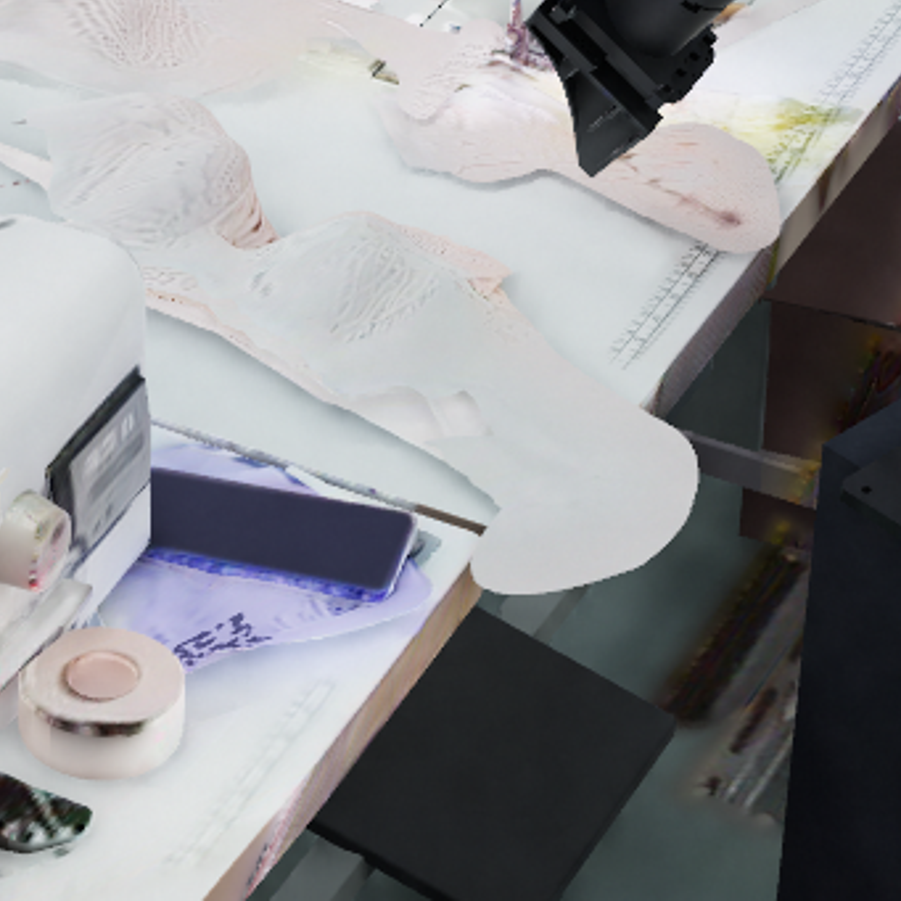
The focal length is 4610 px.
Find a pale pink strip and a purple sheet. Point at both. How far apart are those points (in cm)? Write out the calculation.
Pale pink strip: pixel (741, 30), depth ~ 302.7 cm
Purple sheet: pixel (262, 611), depth ~ 251.0 cm
Difference across the image ~ 43.8 cm
Depth difference = 302.7 - 251.0 = 51.7 cm
Straight-line distance = sqrt(difference across the image**2 + depth difference**2) = sqrt(43.8**2 + 51.7**2) = 67.8 cm
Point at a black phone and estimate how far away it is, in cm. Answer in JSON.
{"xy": [360, 535], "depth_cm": 256.4}
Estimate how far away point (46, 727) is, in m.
2.40
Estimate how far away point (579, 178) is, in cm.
287.8
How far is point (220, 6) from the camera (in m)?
3.00
